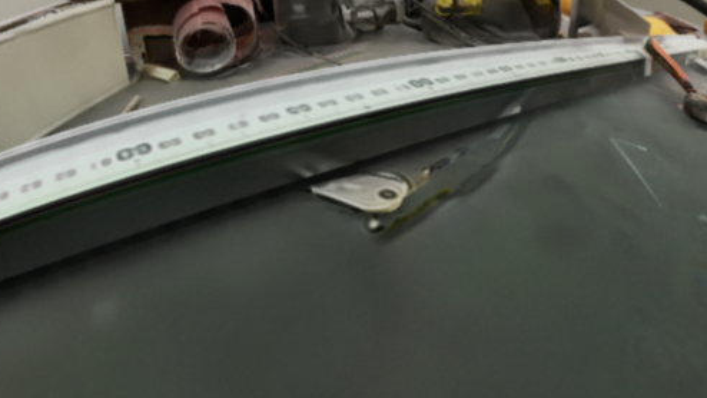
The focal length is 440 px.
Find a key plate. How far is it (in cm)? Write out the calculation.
Position in the image: (382, 195)
Edge pixels: (313, 193), (404, 193)
Size in pixels = 404 − 313 = 91 px
Real size ≈ 2.6 cm
Distance from the camera = focal length × real size ÷ size in pixels = 440 × 2.6 ÷ 91 = 12.6 cm
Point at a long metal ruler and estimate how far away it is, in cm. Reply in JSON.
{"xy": [39, 208], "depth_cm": 9.0}
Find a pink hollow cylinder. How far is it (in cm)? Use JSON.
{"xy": [205, 40], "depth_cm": 27.9}
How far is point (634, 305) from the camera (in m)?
0.081
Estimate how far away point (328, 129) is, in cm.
12.3
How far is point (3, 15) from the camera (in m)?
0.577
